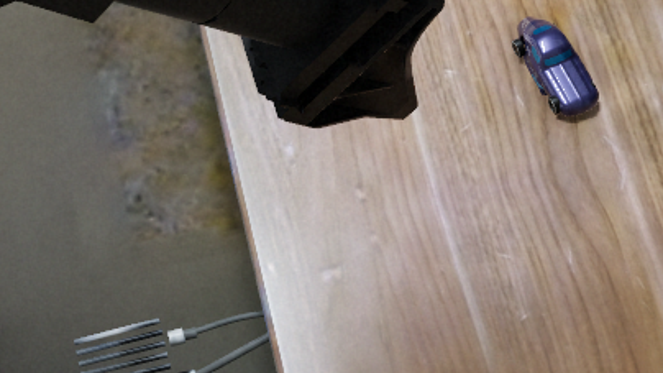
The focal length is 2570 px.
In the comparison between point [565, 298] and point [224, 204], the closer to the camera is point [565, 298].
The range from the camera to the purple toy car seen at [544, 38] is 1.5 m.
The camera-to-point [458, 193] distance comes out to 1.5 m.
